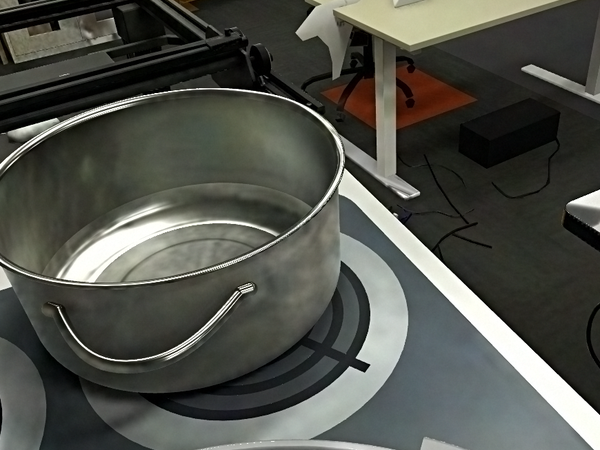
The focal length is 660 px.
depth to the silver pot seen at (x=176, y=293) (inches):
7
farther from camera (the spot at (x=161, y=125) vs the spot at (x=34, y=299)):
spot at (x=161, y=125)
more distant: the spot at (x=267, y=366) or the spot at (x=542, y=430):
spot at (x=267, y=366)
depth at the spot at (x=52, y=253) (inches):
10
